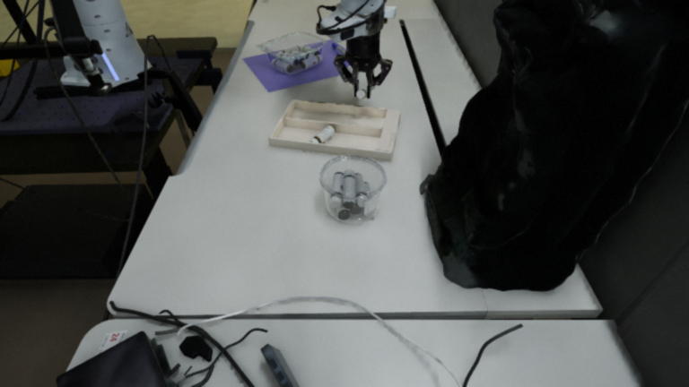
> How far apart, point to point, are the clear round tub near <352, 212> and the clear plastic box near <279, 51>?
Roughly 26.1 inches.
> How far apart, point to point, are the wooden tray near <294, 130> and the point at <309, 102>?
Roughly 4.0 inches.
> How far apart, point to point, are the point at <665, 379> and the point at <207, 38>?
Roughly 57.5 inches.
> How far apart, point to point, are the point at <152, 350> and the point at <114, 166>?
Roughly 18.2 inches.
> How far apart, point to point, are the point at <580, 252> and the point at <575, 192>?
Roughly 5.6 inches.
